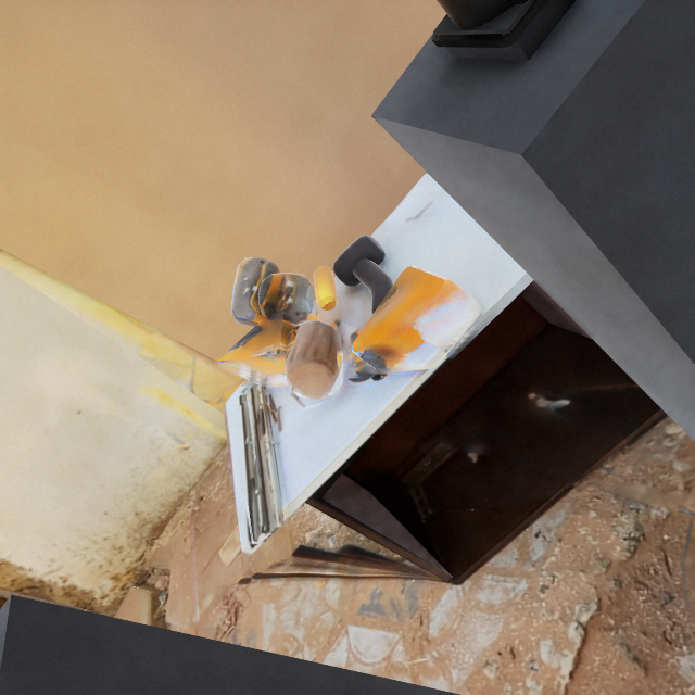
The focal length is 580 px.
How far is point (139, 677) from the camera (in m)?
0.395
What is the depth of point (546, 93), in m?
0.222
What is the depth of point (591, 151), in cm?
22.7
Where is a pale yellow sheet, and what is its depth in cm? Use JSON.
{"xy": [197, 377], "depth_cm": 137.9}
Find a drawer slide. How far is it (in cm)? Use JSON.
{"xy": [260, 400], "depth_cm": 96.6}
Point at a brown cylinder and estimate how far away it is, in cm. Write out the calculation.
Pixel: (323, 354)
Endpoints: (313, 320), (313, 399)
Apparent size = 399 - 320 = 79 px
Real size: about 11.0 cm
Depth = focal length * real size / apparent size = 580 * 11.0 / 79 = 80.8 cm
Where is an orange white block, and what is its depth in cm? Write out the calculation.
Pixel: (405, 314)
Endpoints: (366, 362), (418, 267)
Apparent size = sqrt((418 - 366)^2 + (362 - 267)^2) = 108 px
Real size: about 13.7 cm
Depth = focal length * real size / apparent size = 580 * 13.7 / 108 = 73.6 cm
